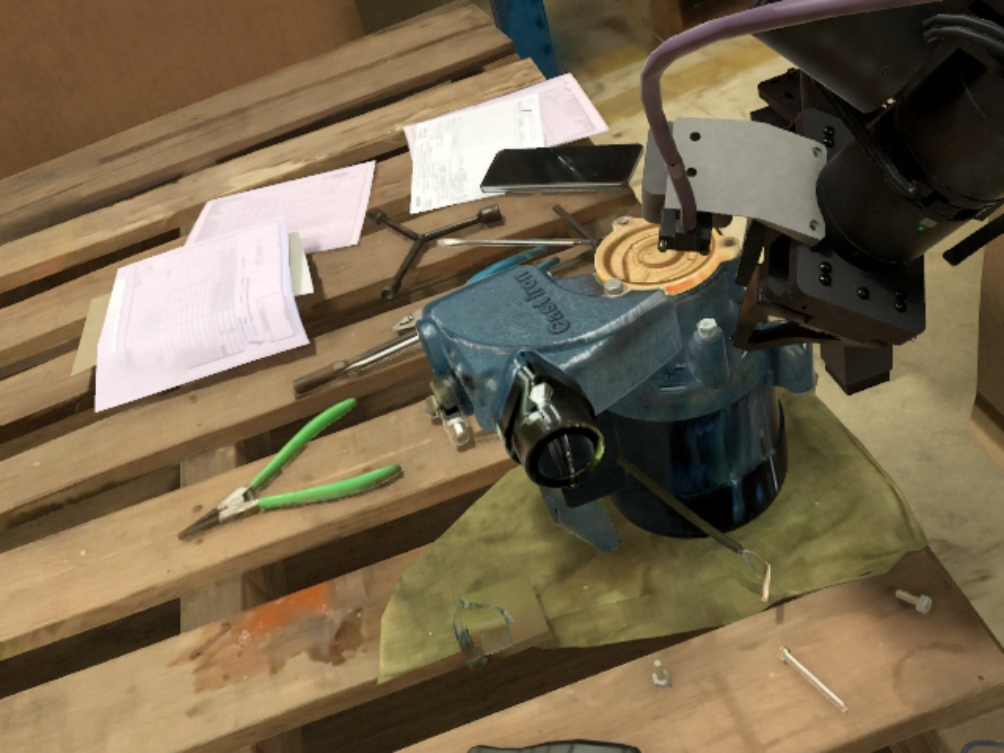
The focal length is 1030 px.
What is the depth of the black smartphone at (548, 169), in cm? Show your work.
Real span ≈ 16.4 cm
Opposite edges: (486, 172), (638, 166)
Apparent span = sqrt((638 - 486)^2 + (172 - 166)^2) = 152 px
Distance = focal length * real span / apparent span = 1030 * 16.4 / 152 = 111.1 cm
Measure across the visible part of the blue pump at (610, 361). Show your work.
Real span ≈ 23.5 cm
Opposite edges: (457, 288), (787, 447)
Apparent span = sqrt((787 - 457)^2 + (447 - 288)^2) = 366 px
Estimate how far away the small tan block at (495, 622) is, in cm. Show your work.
Real span ≈ 5.6 cm
Opposite edges: (456, 638), (539, 605)
Apparent span = sqrt((539 - 456)^2 + (638 - 605)^2) = 89 px
Distance = focal length * real span / apparent span = 1030 * 5.6 / 89 = 64.8 cm
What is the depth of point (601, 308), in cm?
56.8
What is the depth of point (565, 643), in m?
0.660
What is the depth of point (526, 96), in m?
1.221
